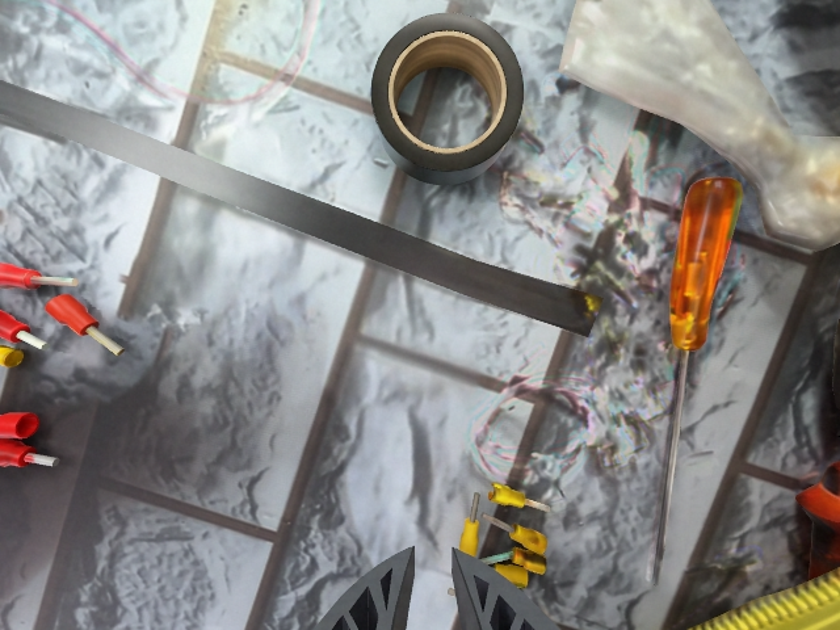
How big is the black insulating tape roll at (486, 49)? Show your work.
True span ~ 5.6 cm
Opposite edges: (371, 99), (523, 99)
Apparent span = 523 - 371 = 152 px
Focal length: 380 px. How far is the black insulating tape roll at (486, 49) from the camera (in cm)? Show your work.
Distance = focal length * true span / apparent span = 380 * 5.6 / 152 = 14.0 cm
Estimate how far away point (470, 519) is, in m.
0.169
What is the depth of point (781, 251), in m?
0.165
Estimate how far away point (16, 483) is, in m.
0.170
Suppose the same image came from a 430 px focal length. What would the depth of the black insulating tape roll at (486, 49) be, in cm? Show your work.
Distance = focal length * true span / apparent span = 430 * 5.6 / 152 = 15.8 cm
